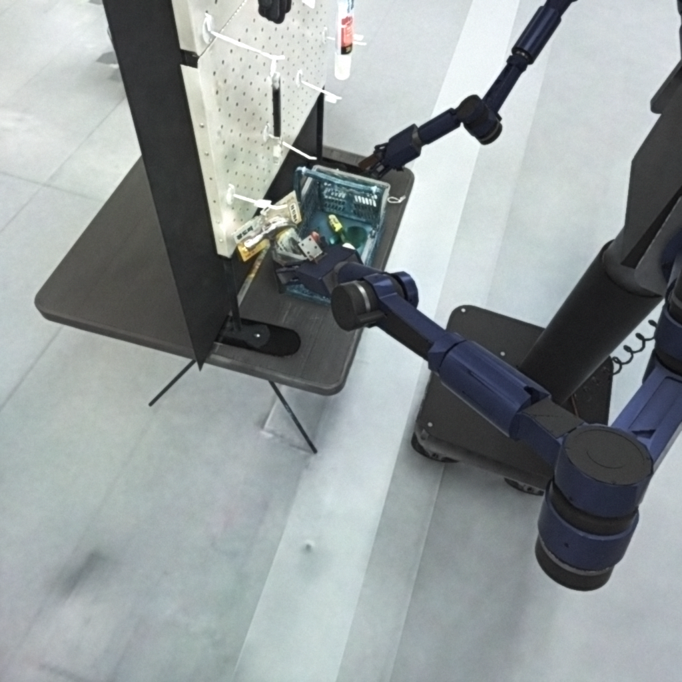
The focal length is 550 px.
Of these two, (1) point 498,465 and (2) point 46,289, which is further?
(1) point 498,465

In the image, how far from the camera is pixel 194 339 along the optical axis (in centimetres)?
113.4

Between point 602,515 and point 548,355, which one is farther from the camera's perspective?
point 548,355

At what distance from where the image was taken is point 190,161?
2.893 ft

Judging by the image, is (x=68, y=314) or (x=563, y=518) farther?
(x=68, y=314)

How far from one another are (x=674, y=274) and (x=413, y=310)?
1.169 ft

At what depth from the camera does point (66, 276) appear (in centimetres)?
133.9

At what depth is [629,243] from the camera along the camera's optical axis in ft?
3.134

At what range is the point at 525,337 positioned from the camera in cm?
174.7

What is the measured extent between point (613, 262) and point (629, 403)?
1.895 feet

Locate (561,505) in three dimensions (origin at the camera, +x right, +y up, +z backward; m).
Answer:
(0.199, -0.148, -0.499)

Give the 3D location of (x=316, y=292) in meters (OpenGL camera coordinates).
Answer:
(-0.041, 0.080, -0.908)

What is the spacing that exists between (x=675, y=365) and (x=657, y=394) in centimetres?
4.6

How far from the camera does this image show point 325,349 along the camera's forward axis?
1278mm

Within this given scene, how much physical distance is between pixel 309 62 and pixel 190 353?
68.5 centimetres

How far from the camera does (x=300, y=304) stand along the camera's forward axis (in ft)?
4.391

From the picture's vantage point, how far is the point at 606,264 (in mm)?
1129
